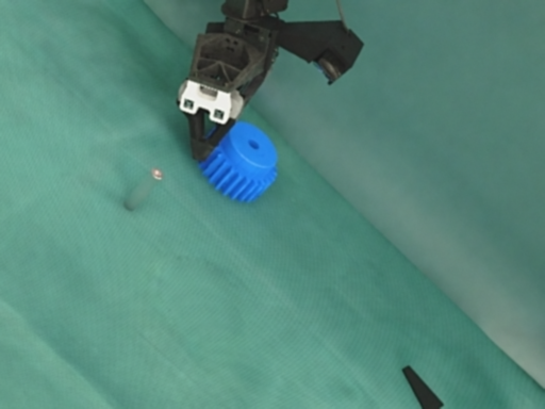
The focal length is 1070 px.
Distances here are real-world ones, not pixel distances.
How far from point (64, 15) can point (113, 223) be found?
26.9 cm

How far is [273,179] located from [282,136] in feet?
0.42

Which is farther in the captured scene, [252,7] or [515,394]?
[515,394]

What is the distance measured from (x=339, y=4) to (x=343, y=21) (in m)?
0.02

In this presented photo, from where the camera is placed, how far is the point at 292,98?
120.0cm

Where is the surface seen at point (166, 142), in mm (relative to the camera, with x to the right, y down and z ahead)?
(-106, -62, 1071)

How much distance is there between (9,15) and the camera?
3.421ft

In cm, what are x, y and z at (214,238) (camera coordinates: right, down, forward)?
(-5.6, 3.2, 102.3)

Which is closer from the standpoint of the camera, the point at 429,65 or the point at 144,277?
the point at 144,277

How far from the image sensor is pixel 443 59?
113.0cm

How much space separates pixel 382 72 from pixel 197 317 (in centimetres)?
37.8

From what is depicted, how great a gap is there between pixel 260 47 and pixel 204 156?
0.405 feet

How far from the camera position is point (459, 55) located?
3.682 ft

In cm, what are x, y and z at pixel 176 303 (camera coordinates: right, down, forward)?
(-8.4, 8.6, 93.4)

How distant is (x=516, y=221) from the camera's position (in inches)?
46.30

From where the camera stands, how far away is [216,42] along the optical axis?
1013 millimetres

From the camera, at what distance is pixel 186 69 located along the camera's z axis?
1176mm

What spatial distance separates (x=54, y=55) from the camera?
1047 millimetres

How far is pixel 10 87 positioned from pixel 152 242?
0.19m

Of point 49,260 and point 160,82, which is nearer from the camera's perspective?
point 49,260

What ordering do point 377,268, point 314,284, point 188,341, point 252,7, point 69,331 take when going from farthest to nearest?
point 377,268
point 314,284
point 252,7
point 188,341
point 69,331

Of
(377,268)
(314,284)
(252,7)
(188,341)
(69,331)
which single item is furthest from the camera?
(377,268)

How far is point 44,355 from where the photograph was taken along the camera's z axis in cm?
81.1
